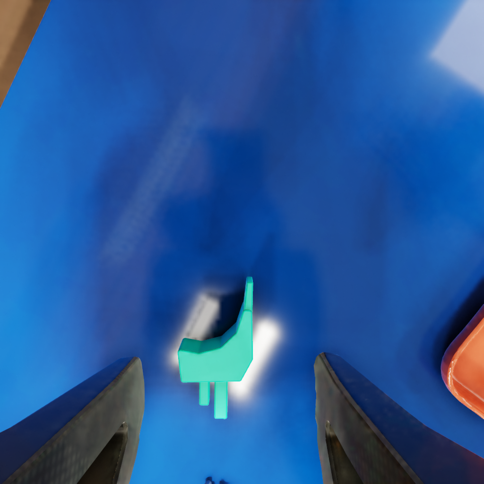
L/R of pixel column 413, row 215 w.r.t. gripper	right
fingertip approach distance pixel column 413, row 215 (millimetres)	34
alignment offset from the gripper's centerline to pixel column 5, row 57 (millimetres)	left: 67; up: 72
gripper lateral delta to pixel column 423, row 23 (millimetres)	right: 53
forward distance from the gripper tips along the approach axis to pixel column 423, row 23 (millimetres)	48
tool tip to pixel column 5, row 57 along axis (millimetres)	52
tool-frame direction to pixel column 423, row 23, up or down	up
